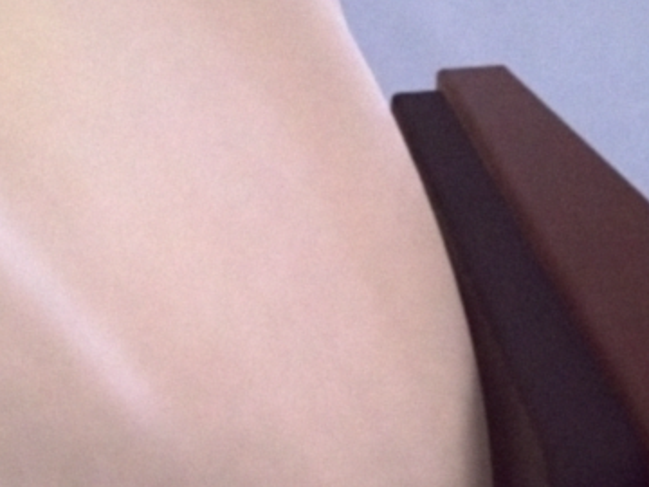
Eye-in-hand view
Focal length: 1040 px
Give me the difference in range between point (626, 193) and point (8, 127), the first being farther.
1.0 inches.
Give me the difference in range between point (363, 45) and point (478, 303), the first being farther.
6.5 inches.
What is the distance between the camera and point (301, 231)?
1.1 inches.
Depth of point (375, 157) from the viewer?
1.3 inches.
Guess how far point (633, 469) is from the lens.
1.3 inches.
